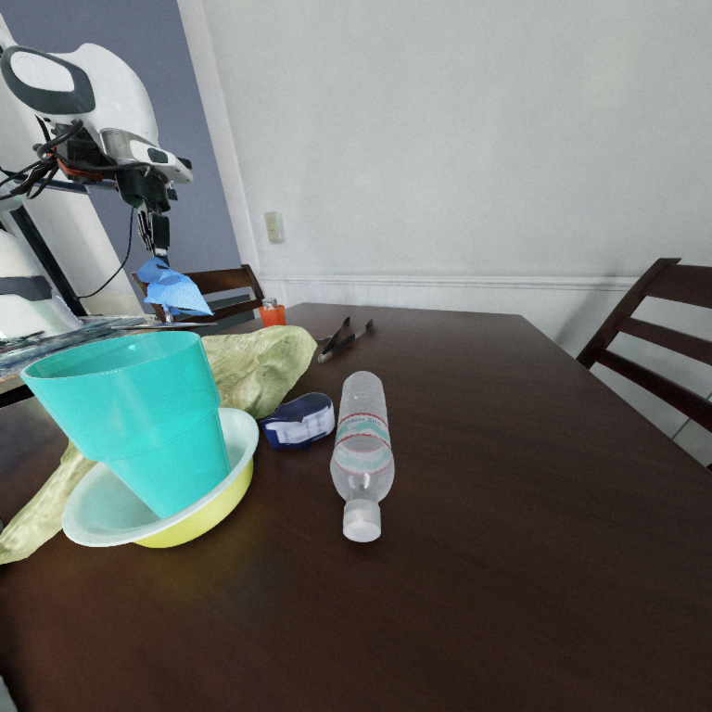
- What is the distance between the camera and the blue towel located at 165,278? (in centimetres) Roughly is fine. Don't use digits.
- forty-seven centimetres
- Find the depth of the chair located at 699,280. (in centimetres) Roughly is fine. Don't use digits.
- forty-five centimetres
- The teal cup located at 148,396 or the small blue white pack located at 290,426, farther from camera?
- the small blue white pack
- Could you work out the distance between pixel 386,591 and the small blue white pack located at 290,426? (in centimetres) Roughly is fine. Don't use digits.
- sixteen centimetres
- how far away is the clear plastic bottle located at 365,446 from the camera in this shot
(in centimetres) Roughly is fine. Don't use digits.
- nineteen centimetres
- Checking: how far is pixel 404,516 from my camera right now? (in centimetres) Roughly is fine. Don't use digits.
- nineteen centimetres
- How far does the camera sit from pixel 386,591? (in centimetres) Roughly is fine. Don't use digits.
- fifteen centimetres
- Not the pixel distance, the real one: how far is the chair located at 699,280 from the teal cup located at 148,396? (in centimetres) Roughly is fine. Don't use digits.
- ninety-five centimetres
